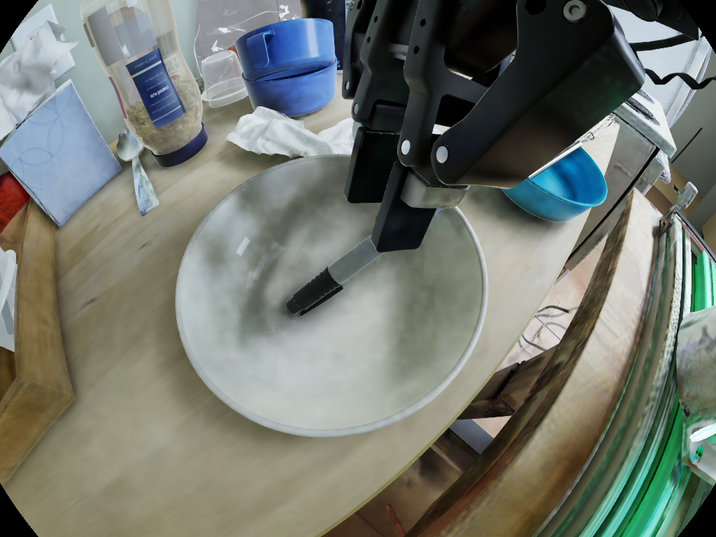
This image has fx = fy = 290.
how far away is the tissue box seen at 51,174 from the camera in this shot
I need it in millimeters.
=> 172
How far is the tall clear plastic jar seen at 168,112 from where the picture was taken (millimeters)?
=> 190
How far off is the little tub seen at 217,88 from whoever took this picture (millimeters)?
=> 284
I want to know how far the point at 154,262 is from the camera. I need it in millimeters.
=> 184
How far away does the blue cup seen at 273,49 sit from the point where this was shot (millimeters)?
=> 203
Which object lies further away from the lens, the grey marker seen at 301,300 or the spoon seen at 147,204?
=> spoon
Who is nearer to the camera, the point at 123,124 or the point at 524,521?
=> point at 524,521
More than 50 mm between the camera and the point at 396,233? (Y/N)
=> Y.
